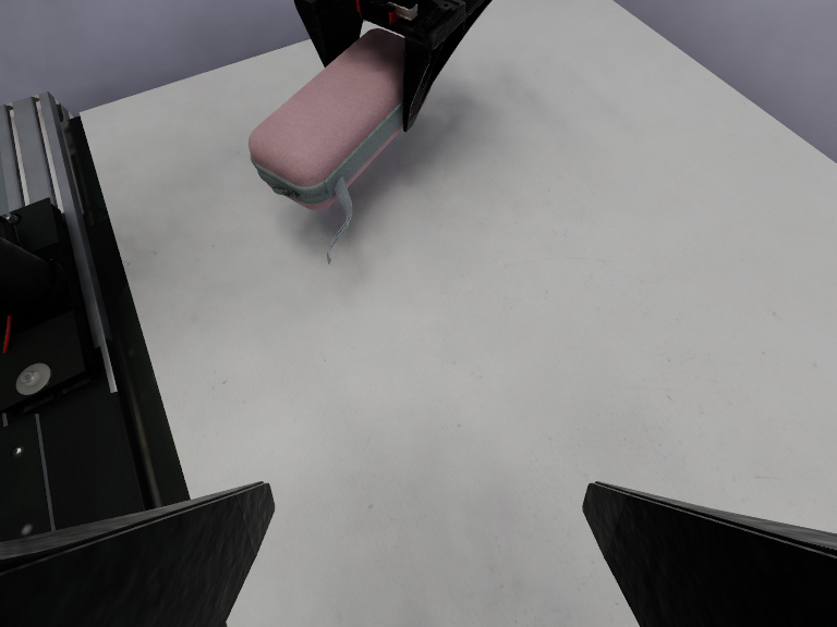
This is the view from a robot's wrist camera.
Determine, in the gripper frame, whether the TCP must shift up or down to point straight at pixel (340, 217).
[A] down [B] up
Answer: [B] up
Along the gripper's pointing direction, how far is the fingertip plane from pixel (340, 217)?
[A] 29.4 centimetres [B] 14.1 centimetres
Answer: [A] 29.4 centimetres
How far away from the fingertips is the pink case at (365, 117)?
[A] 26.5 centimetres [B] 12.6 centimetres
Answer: [A] 26.5 centimetres
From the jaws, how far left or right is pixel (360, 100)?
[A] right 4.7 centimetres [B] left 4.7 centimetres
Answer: [B] left 4.7 centimetres
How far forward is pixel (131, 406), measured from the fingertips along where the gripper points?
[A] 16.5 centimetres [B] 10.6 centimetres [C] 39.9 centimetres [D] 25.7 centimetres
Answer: [A] 16.5 centimetres
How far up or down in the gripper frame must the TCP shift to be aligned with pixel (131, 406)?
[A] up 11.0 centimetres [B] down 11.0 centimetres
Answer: [B] down 11.0 centimetres
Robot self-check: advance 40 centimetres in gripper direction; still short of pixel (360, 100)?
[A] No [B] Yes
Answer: [A] No
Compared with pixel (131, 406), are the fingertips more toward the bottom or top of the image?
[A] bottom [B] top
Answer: [A] bottom
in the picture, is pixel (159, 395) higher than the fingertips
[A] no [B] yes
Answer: [B] yes
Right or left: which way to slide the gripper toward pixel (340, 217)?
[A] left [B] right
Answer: [A] left
